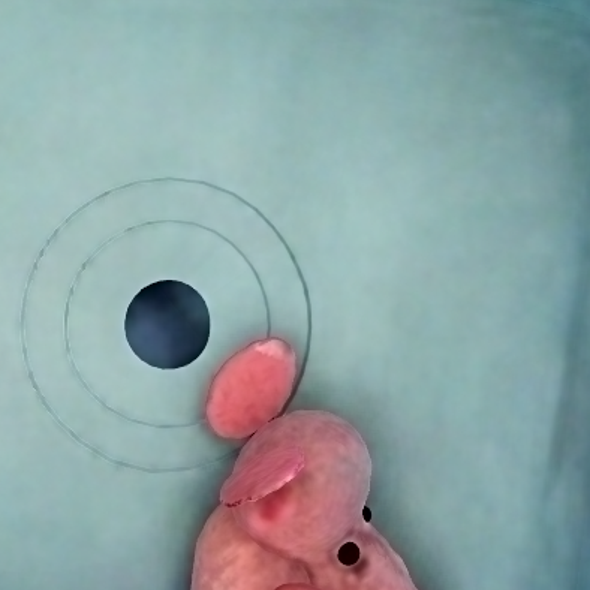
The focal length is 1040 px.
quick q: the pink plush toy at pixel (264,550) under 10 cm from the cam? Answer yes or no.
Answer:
No
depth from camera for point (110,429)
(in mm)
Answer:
Approximately 217 mm
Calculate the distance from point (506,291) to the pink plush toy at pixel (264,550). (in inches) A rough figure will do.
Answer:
Approximately 3 in
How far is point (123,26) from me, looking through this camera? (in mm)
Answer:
Approximately 215 mm
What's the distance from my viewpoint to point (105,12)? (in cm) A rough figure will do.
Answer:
Approximately 21 cm
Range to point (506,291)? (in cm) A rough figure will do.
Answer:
Approximately 22 cm
